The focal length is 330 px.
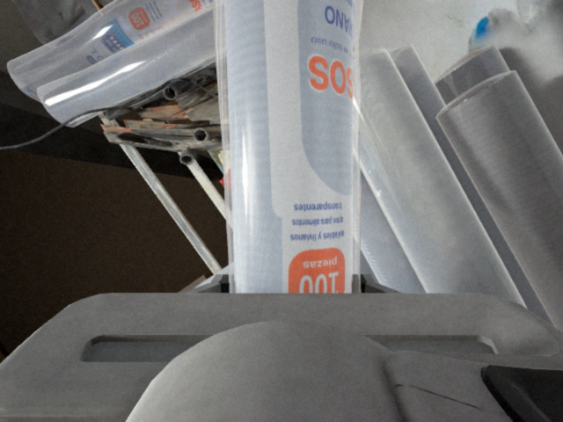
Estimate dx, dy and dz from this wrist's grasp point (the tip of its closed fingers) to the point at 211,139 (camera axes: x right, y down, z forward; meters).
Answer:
(-0.156, -0.200, 0.500)

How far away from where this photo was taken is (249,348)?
0.070m

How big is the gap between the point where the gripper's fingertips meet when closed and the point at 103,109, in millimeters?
645

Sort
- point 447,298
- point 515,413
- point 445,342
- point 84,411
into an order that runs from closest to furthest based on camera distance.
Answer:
point 515,413 → point 84,411 → point 445,342 → point 447,298

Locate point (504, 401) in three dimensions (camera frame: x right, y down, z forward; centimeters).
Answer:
(4.5, 3.8, 6.4)

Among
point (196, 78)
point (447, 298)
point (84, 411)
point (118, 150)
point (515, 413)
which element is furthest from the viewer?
point (118, 150)

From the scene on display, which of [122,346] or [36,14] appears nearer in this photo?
[122,346]

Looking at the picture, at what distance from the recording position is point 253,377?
0.199 ft

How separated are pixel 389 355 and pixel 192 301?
100 mm

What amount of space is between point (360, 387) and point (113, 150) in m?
1.458

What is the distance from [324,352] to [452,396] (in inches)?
1.03

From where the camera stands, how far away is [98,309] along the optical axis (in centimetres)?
14.4

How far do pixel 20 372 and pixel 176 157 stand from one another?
1891 millimetres

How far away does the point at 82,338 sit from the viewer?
0.122m

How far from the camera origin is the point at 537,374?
7.4 cm

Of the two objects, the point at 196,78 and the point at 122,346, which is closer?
the point at 122,346

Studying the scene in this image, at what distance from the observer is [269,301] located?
0.482ft

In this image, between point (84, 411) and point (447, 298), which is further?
point (447, 298)

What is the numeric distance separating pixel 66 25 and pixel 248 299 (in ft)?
2.547

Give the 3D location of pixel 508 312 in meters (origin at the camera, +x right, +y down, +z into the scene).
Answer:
(0.092, 0.041, 0.128)

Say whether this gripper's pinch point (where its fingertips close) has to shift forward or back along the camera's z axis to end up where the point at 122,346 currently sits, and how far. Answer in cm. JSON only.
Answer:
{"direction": "back", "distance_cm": 8.9}

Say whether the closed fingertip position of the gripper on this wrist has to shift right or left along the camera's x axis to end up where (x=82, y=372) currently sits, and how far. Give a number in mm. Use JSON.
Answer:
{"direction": "left", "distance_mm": 68}

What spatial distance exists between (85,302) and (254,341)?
113 millimetres

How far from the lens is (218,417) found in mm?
53

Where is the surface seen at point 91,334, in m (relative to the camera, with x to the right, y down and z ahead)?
(-0.070, 0.046, 0.124)

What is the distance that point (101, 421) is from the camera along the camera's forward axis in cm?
9.0

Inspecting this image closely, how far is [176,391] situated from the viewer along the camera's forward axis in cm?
6.5
